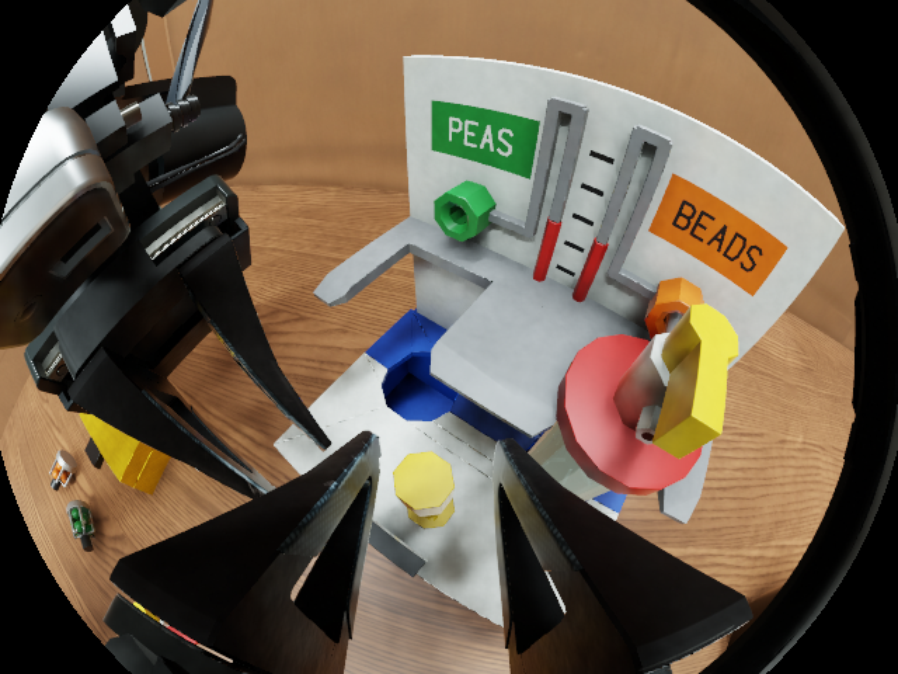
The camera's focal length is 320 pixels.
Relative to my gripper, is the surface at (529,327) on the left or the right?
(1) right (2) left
1
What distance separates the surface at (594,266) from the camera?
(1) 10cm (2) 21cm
1
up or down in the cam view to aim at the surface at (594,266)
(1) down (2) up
2
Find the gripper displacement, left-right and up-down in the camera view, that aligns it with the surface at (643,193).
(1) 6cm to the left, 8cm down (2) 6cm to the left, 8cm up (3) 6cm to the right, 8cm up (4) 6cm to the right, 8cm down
3
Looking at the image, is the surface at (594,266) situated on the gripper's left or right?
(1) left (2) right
2
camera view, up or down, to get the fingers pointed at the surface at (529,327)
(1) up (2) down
1
